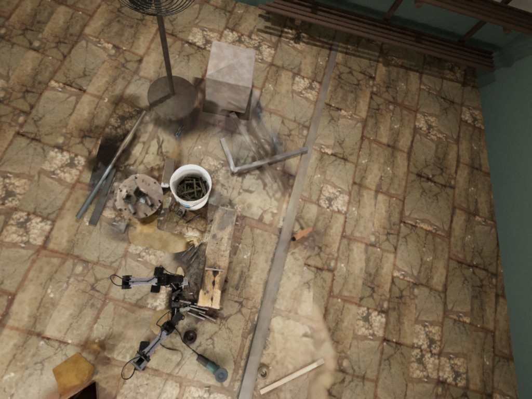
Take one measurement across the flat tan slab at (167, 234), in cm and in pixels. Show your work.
Physical size: about 61.6 cm
Endpoints: (128, 226), (201, 242)
Size in pixels = sqrt((201 - 128)^2 + (242 - 226)^2) = 75 px
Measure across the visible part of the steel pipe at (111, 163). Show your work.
Physical size: about 108.8 cm
Endpoints: (77, 217), (145, 111)
Size in pixels = sqrt((145 - 77)^2 + (217 - 111)^2) = 126 px
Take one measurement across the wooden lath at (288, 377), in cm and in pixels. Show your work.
Physical size: about 58.3 cm
Endpoints: (260, 391), (323, 360)
Size in pixels = sqrt((323 - 260)^2 + (391 - 360)^2) = 70 px
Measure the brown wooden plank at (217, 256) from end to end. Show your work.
Physical size: about 81.6 cm
Endpoints: (208, 307), (226, 207)
Size in pixels = sqrt((226 - 208)^2 + (307 - 207)^2) = 102 px
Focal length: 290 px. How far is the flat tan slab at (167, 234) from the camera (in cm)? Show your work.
Distance from the camera = focal length * physical size / size in pixels = 290 * 61.6 / 75 = 238.2 cm
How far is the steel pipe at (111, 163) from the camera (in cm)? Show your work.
Distance from the camera = focal length * physical size / size in pixels = 290 * 108.8 / 126 = 250.4 cm
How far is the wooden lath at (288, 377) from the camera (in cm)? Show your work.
Distance from the camera = focal length * physical size / size in pixels = 290 * 58.3 / 70 = 241.5 cm
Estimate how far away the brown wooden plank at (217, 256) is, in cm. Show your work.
Distance from the camera = focal length * physical size / size in pixels = 290 * 81.6 / 102 = 232.0 cm
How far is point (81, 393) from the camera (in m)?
2.044
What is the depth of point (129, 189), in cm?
238.1
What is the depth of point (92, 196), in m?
2.355
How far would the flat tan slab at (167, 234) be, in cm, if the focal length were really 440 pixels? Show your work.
Distance from the camera = focal length * physical size / size in pixels = 440 * 61.6 / 75 = 361.4 cm
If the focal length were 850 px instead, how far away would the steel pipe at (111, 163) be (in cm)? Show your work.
Distance from the camera = focal length * physical size / size in pixels = 850 * 108.8 / 126 = 734.0 cm
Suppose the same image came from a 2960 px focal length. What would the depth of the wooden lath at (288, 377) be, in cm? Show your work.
Distance from the camera = focal length * physical size / size in pixels = 2960 * 58.3 / 70 = 2465.3 cm
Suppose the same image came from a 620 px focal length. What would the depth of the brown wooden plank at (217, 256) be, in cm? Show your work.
Distance from the camera = focal length * physical size / size in pixels = 620 * 81.6 / 102 = 496.0 cm
